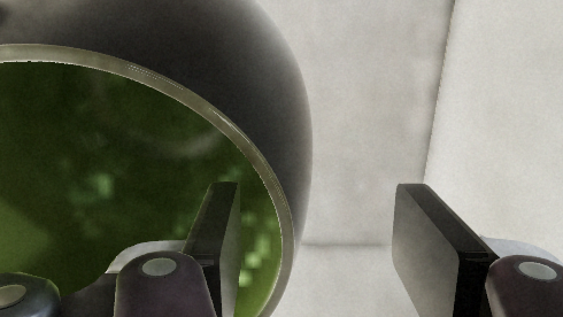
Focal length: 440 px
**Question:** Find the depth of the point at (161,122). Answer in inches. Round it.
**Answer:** About 8 in from the camera.

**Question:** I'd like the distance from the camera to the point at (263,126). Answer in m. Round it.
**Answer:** About 0.08 m from the camera.

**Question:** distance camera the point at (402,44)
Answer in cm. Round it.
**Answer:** 35 cm.

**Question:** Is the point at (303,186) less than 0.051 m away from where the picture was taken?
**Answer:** No.

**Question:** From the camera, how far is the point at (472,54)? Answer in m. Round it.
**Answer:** The camera is 0.30 m from the point at (472,54).

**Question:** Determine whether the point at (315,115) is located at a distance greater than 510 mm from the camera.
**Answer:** No.

